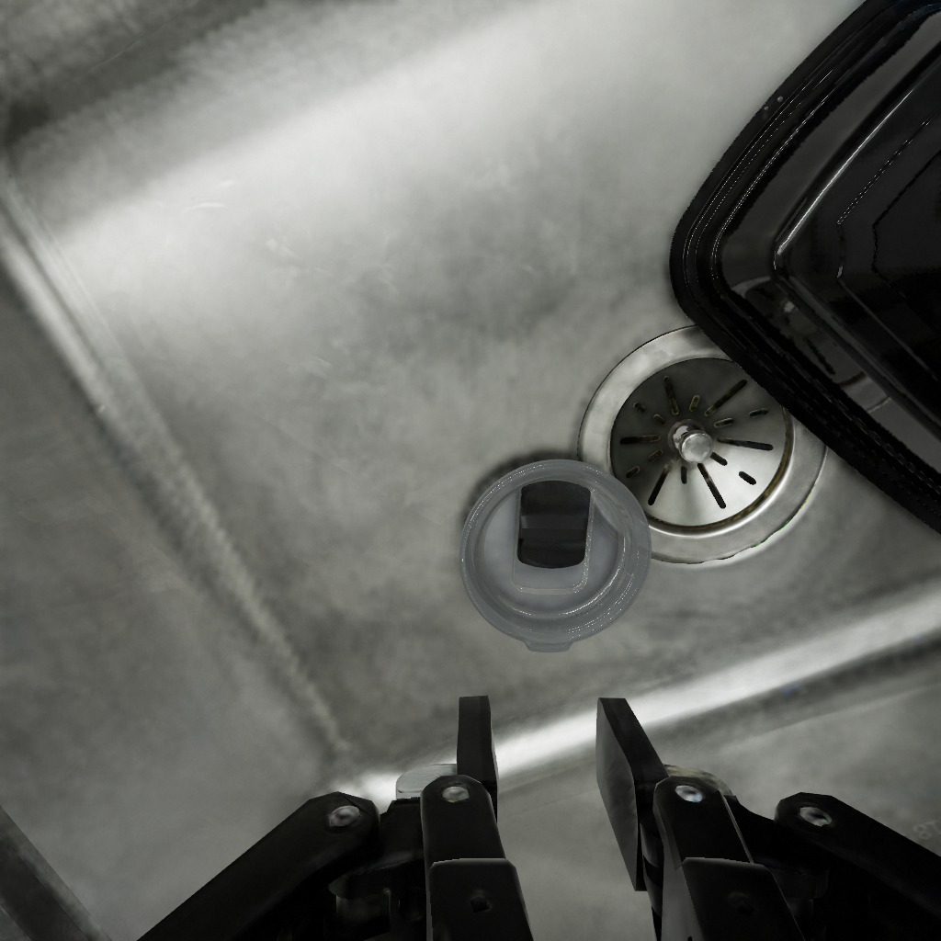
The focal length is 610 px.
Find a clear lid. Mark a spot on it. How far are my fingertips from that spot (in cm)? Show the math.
Where the fingertips would meet: pixel (541, 734), depth ≈ 15.1 cm
Clear lid: pixel (557, 561), depth ≈ 29.2 cm
Ahead = object depth - fingertip depth = 29.2 - 15.1 = 14.1 cm
Right of the fingertips ≈ 2.4 cm
Down from the fingertips ≈ -2.2 cm
Distance = √(ahead² + right² + down²) = √(14.1² + 2.4² + (-2.2)²) = 14.5 cm
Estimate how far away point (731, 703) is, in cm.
30.6
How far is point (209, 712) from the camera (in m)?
0.277
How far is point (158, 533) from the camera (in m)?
0.281
